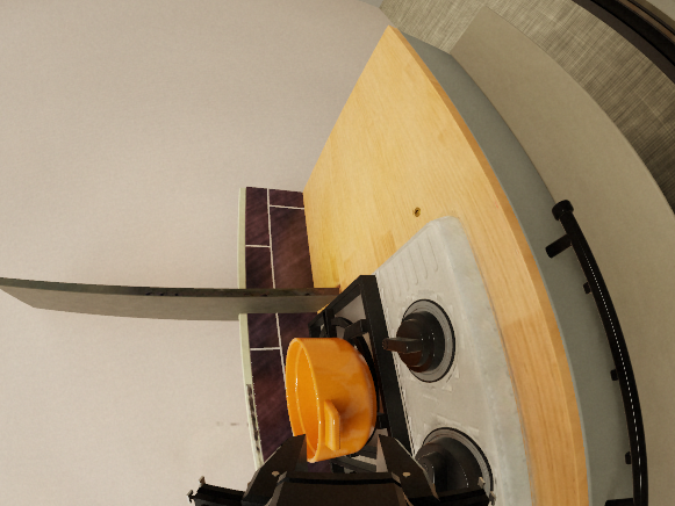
please estimate depth for the orange pot at x=346, y=424
Use a full sentence. Answer: From the look of it, the orange pot at x=346, y=424 is 6.2 in from the camera.
Say the depth of point x=409, y=396. Tell me briefly. Answer: Measured from the camera, point x=409, y=396 is 7.0 in away.
Compute the depth of point x=589, y=225 in camera coordinates. Tell me briefly. Answer: Point x=589, y=225 lies at roughly 6.1 in from the camera.
Point x=28, y=284 closer than point x=546, y=31? (Y/N) Answer: Y
Checking: how far is point x=174, y=306 from my camera right now? Tell me briefly. Answer: The photo places point x=174, y=306 at a depth of 11.8 in.
Would you say point x=359, y=325 sits under 4 in away from the camera? (Y/N) Answer: N
Report the depth value at point x=591, y=128. Tell me briefly. Answer: From the lens, point x=591, y=128 is about 5.7 in away.
